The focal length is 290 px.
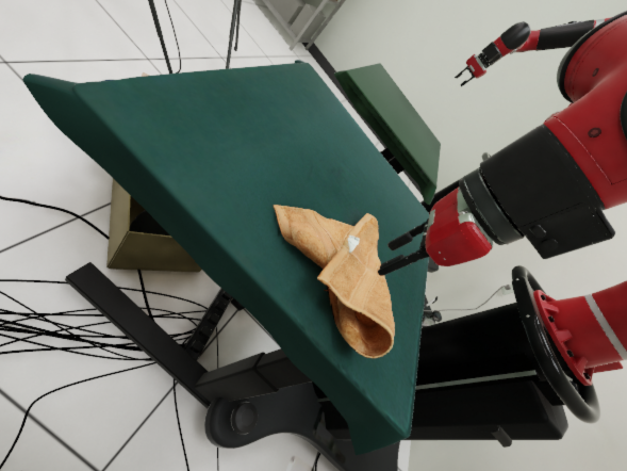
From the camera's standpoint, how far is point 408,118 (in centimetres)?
155.5

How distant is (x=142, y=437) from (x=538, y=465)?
137.5 centimetres

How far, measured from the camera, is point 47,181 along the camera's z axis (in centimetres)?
92.0

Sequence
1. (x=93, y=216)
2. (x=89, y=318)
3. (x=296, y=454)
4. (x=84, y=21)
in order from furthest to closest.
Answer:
1. (x=84, y=21)
2. (x=296, y=454)
3. (x=93, y=216)
4. (x=89, y=318)

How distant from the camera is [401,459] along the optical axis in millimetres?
1396

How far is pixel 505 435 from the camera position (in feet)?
2.220

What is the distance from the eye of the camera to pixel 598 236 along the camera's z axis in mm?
228

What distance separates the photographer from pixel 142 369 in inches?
34.10

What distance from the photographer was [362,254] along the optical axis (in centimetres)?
56.6

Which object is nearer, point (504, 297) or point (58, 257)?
point (58, 257)

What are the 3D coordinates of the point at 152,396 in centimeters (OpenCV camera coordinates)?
(-48.1, 48.1, 85.4)

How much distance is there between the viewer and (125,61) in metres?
1.364

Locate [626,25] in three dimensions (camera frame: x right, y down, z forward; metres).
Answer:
(0.255, -0.172, 0.236)

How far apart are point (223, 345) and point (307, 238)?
2.604 ft

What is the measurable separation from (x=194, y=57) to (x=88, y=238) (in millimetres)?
1376

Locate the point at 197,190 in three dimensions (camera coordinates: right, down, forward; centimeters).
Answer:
(-16.4, -6.4, 40.0)

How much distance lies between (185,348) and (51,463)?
371mm

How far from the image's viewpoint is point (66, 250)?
34.30 inches

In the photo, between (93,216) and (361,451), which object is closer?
(361,451)

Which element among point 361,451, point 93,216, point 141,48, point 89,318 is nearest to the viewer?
point 361,451

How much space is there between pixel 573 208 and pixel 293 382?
61.1cm

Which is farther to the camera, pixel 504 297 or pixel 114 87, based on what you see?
pixel 504 297

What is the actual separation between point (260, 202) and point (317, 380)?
30.5 centimetres
